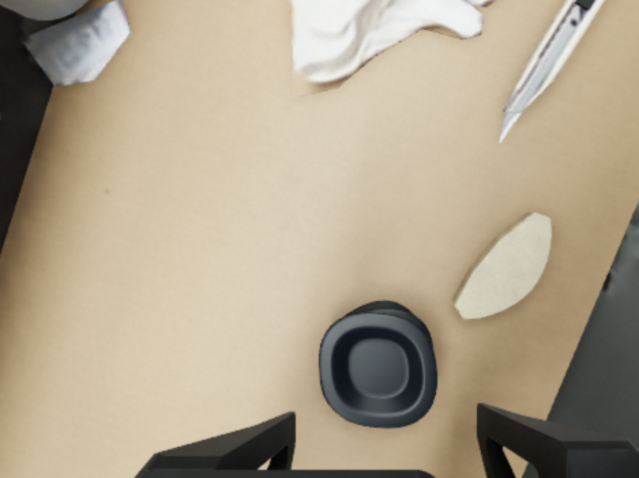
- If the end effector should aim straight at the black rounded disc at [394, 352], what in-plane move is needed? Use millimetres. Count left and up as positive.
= (-6, +8)
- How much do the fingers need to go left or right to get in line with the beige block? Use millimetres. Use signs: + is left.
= -68
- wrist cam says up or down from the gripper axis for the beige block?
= up
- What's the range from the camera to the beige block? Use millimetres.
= 225
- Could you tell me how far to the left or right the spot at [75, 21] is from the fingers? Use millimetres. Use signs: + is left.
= +168
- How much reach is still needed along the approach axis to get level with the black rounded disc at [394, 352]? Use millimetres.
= 54
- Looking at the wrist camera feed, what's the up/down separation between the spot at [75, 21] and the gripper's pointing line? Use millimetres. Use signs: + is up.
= +187
